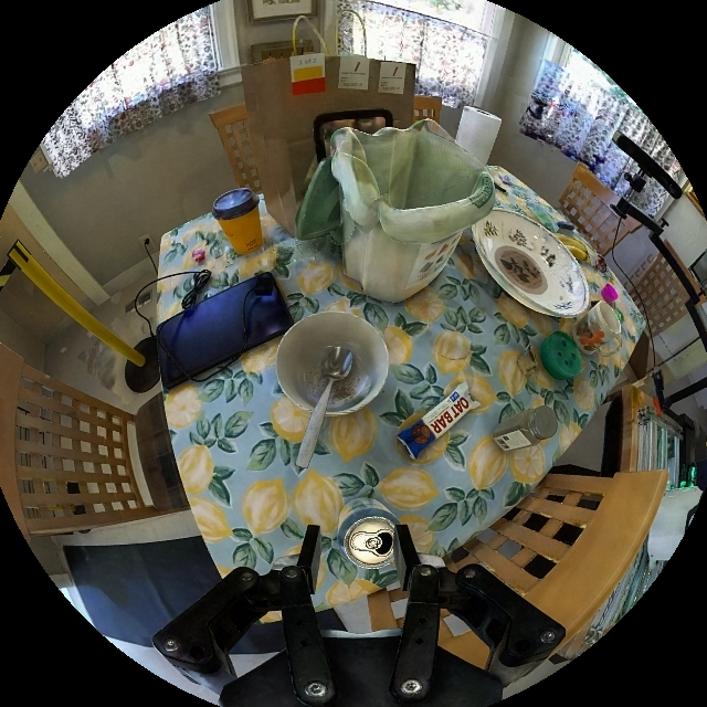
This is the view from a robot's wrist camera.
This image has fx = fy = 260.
> Depth of the compost bin at (415,178) from the viewer? No need to be exact.
About 41 centimeters from the camera.
> Pixel (158,407) is how far from the camera? No need to be exact.
Its depth is about 61 centimeters.
> Depth order question: does the tablet at (197,341) come after pixel (171,435) going away from the camera? Answer yes or no.
Yes.
